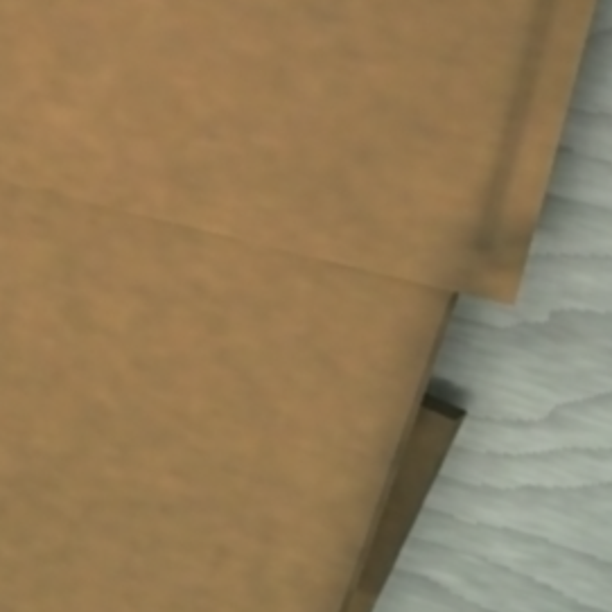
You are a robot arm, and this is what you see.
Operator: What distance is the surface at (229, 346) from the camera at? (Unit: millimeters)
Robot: About 196 millimeters
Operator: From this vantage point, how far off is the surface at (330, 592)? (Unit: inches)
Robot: About 8.1 inches
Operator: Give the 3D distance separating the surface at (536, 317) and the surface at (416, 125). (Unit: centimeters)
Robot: About 3.4 centimeters
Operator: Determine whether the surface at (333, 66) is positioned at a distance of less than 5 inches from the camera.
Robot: No
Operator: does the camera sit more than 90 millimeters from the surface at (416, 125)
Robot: Yes
